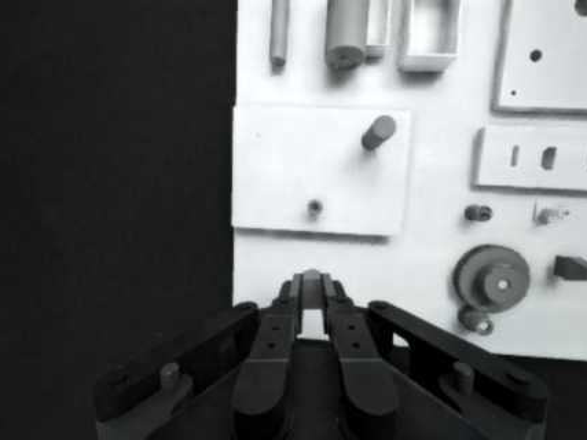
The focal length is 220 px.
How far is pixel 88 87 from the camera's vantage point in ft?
0.729

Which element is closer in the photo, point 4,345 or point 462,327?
point 462,327

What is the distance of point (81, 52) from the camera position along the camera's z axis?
0.219m

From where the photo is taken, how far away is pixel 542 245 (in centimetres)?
18.5

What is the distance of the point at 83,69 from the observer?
0.725 ft

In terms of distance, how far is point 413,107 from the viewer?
0.608 feet

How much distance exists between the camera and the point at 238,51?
7.74 inches

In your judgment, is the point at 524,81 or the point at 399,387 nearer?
the point at 399,387

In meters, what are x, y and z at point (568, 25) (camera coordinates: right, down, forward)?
(0.219, -0.154, 0.159)

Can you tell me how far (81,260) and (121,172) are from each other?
0.105 meters

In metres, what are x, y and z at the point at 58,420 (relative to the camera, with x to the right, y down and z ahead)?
(-0.270, 0.232, 0.270)

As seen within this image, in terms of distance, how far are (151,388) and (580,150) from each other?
0.319 m

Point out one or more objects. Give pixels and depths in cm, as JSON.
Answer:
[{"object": "small dark stepped cylinder", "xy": [480, 216], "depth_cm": 17.6}, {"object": "thin gray cylinder", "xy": [281, 11], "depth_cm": 17.6}, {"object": "gray angular block", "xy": [575, 267], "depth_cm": 16.9}, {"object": "thick gray cylinder", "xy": [342, 43], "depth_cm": 15.7}, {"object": "small grey gear", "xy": [466, 319], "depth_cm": 19.0}, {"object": "large gray gear", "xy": [479, 283], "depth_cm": 18.1}]

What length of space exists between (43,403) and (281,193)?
0.371 metres

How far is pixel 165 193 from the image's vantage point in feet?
0.740

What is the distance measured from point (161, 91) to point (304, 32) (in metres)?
0.143

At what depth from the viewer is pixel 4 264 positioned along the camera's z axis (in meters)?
0.254

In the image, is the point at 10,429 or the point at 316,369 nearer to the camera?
the point at 316,369
